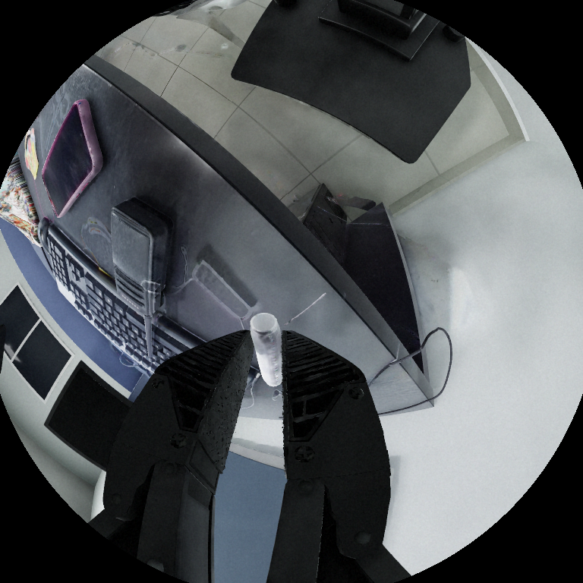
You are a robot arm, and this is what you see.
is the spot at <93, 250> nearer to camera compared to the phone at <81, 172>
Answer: Nope.
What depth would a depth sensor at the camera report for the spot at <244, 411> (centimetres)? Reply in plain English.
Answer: The depth is 47.1 centimeters.
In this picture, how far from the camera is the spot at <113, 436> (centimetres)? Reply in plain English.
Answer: It's 38.5 centimeters away.
